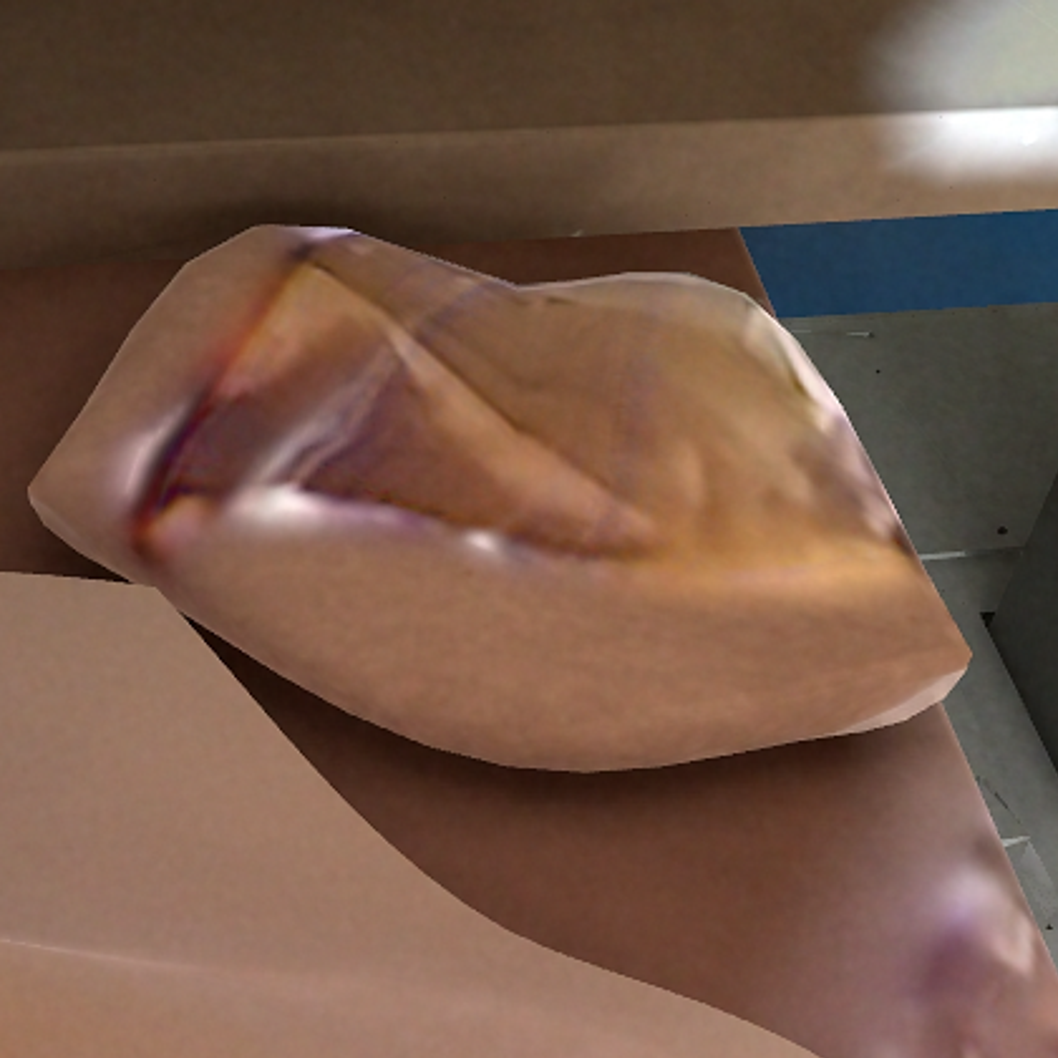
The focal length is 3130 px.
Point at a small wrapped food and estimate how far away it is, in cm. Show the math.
Pixel: (419, 416)
Edge pixels: (55, 450), (921, 560)
Size in pixels = √((921 - 55)² + (560 - 450)²) = 873 px
Physical size ≈ 16.9 cm
Distance = focal length · physical size / size in pixels = 3130 · 16.9 / 873 = 60.6 cm
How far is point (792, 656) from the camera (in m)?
0.594
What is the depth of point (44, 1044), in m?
0.423
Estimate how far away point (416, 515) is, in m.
0.598
